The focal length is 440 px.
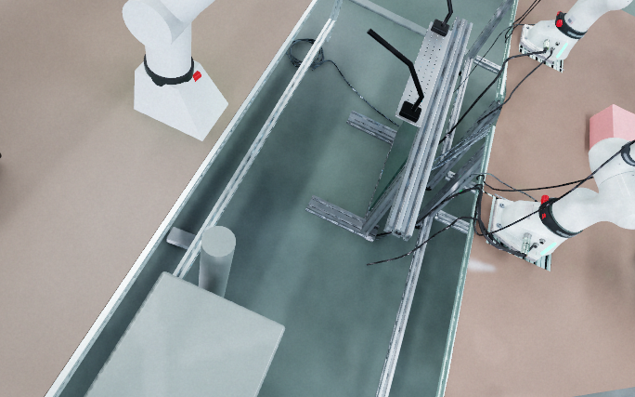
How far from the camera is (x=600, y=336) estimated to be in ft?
4.366

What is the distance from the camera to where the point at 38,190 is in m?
1.131

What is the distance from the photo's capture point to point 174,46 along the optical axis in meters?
1.123

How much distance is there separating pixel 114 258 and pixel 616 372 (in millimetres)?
1433

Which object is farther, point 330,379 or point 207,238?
point 330,379

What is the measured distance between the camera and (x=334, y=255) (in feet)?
6.813

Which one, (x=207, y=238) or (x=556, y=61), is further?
(x=556, y=61)

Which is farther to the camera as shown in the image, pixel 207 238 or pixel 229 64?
pixel 229 64

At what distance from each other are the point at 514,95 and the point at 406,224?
86.0 cm

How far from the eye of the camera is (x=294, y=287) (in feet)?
6.397

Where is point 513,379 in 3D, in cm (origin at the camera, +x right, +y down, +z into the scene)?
(53.3, 49.2, 119.2)

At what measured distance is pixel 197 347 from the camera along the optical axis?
3.713ft

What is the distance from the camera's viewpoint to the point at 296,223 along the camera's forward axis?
6.922ft

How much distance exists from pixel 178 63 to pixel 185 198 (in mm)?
356

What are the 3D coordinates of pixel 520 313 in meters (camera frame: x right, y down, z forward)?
(0.600, 0.340, 1.300)

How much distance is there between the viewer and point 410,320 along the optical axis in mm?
2008

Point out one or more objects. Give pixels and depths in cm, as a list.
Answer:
- small grey block [185,240]: 189.8 cm
- perforated metal plate [435,83]: 170.3 cm
- grey box [216,378]: 110.6 cm

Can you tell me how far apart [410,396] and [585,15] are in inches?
67.67
